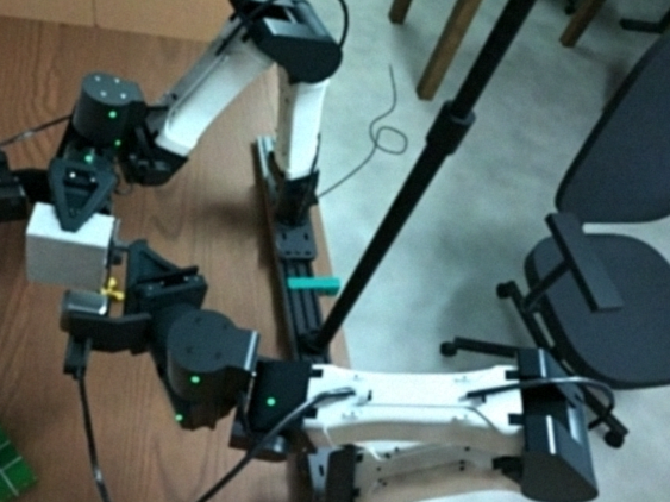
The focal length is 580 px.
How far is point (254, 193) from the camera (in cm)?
112.3
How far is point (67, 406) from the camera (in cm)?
81.3
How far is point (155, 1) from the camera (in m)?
1.254
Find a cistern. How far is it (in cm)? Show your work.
Pixel: (58, 246)
Endpoints: (26, 240), (123, 255)
Span in the image = √((123 − 26)² + (255 − 240)²) = 98 px
Physical span ≈ 9.7 cm
Depth = focal length × physical span ÷ span in the image = 580 × 9.7 ÷ 98 = 57.4 cm
